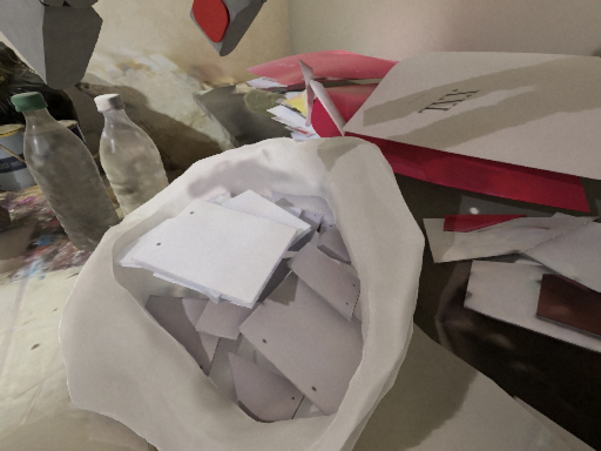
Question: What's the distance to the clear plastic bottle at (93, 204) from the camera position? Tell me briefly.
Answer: Close to 438 millimetres.

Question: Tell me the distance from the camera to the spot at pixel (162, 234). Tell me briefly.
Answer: Estimated at 280 millimetres.

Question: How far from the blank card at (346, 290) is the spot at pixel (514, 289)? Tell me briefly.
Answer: Around 127 millimetres.

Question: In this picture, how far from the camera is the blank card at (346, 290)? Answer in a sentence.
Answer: It's 247 millimetres away.

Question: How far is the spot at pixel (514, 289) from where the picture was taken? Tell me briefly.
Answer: 239 millimetres from the camera.

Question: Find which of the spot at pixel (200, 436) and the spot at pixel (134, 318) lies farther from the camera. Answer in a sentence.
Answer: The spot at pixel (134, 318) is the farther one.

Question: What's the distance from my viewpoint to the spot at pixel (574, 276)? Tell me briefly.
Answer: Roughly 233 millimetres.

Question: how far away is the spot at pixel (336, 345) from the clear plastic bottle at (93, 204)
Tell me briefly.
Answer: Straight line: 393 millimetres.

